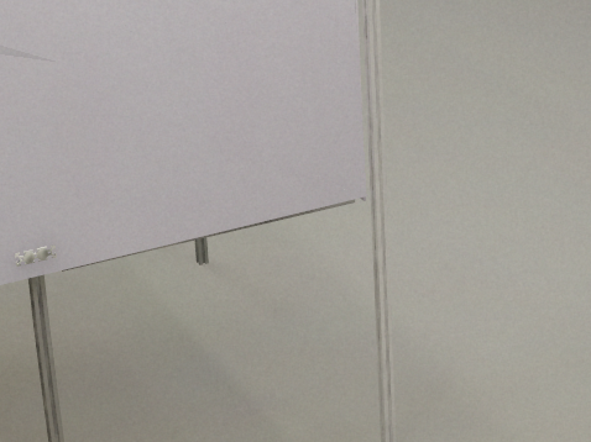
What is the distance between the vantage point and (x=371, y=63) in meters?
4.247

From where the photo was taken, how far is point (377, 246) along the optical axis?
443.5 centimetres

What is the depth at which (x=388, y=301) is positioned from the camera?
14.782ft

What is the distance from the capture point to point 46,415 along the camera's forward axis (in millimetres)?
4332

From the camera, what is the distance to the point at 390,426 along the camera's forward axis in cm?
465.5

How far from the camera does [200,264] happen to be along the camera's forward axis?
5.727 m

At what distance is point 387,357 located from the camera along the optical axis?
15.009 ft

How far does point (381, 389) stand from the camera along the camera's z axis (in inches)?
181.88

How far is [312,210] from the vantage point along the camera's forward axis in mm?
4360
